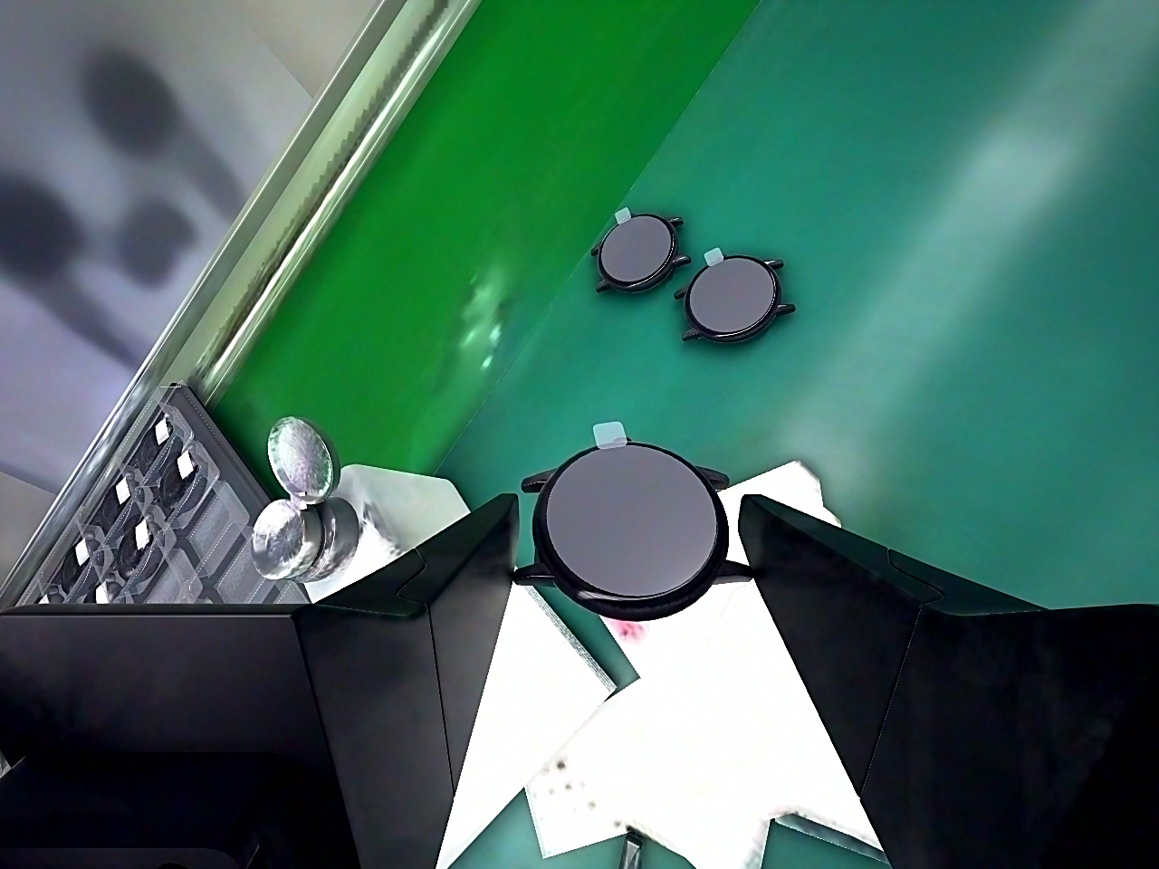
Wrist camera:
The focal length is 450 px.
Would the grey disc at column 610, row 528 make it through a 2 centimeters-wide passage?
No.
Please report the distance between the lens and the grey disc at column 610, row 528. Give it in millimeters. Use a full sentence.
The camera sees the grey disc at column 610, row 528 at a depth of 101 millimeters.
